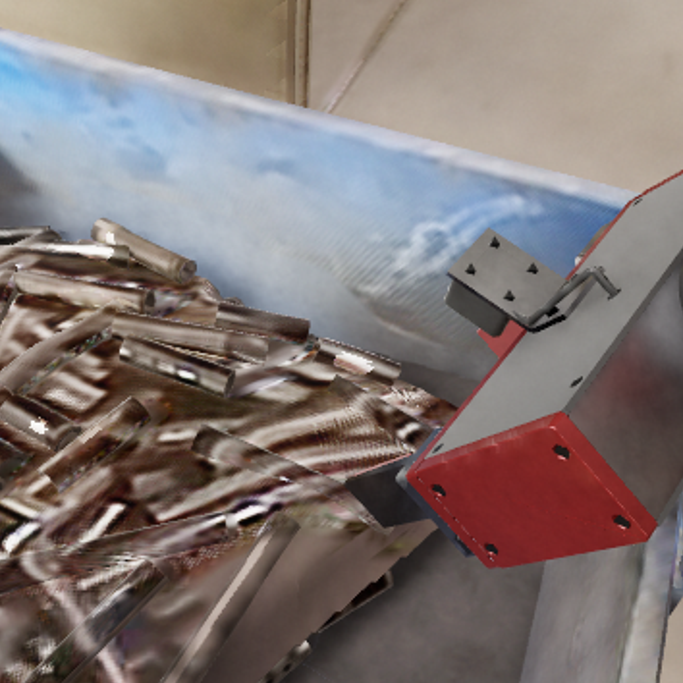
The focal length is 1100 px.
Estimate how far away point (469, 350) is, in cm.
63.5
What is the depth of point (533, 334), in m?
0.36
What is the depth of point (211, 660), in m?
0.48
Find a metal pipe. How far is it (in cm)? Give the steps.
Pixel: (191, 365)
Edges: (121, 346), (233, 385)
Size in the image = √((233 − 121)² + (385 − 346)²) = 119 px
Actual size ≈ 5.7 cm
Depth = focal length × actual size ÷ size in the image = 1100 × 5.7 ÷ 119 = 52.7 cm
